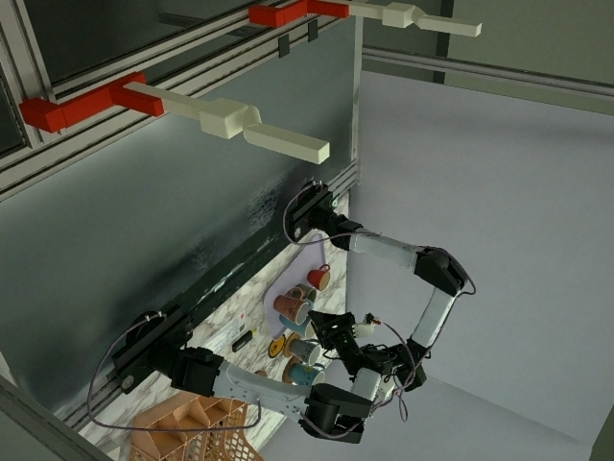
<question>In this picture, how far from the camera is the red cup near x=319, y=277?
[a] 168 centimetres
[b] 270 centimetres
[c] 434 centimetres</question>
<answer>a</answer>
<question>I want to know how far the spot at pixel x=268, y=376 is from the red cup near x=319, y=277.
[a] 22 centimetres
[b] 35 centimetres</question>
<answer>b</answer>
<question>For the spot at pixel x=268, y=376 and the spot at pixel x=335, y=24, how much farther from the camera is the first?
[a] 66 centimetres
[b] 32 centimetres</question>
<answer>b</answer>
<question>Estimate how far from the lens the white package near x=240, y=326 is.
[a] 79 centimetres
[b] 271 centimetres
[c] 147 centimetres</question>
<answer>c</answer>
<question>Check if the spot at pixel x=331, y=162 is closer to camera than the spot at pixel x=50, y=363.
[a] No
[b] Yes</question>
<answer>a</answer>
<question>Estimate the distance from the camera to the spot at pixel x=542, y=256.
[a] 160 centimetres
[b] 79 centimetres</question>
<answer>a</answer>
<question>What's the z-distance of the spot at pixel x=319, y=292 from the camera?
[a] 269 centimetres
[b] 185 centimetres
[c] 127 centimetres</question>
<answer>b</answer>
